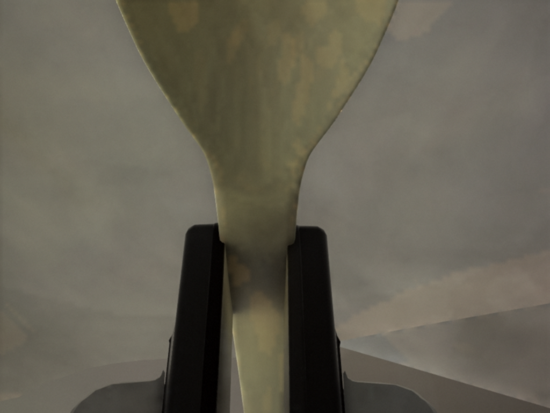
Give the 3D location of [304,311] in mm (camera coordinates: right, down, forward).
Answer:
(4, 14, 81)

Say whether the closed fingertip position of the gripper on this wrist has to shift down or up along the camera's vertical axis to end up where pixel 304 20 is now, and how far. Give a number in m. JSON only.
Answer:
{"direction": "up", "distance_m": 0.033}

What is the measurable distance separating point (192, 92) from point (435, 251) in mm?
118

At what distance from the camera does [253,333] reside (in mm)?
113

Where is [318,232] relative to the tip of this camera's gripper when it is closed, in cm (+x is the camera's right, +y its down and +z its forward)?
(0.9, -0.5, -0.9)

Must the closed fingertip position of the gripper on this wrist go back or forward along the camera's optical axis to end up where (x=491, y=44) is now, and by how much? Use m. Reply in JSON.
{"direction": "forward", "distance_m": 0.031}

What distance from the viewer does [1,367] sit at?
0.743 ft

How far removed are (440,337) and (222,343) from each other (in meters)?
0.152

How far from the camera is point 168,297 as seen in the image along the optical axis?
0.197 meters

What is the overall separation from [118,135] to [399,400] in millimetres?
105

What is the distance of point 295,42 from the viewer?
0.078 metres

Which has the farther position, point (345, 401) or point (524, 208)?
point (524, 208)

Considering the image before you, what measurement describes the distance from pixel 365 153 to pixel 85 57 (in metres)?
0.073

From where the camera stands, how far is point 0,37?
13.4cm

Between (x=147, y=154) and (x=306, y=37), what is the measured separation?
8.8cm

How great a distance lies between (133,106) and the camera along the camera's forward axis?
5.74 inches

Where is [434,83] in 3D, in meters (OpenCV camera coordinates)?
(0.038, -0.029, 0.140)

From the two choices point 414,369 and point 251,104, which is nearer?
point 251,104

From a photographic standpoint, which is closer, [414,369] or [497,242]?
[497,242]

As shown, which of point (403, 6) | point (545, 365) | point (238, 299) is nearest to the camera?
point (238, 299)

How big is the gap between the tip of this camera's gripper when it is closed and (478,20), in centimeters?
7.3

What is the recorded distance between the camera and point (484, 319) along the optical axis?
0.206 metres

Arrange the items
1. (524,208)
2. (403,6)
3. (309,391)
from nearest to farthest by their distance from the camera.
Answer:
(309,391)
(403,6)
(524,208)

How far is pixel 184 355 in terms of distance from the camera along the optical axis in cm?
7.5

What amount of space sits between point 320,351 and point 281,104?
1.31 inches

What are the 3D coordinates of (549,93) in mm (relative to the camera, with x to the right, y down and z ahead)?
(65, -27, 141)

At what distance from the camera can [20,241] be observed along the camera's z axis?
0.179 meters
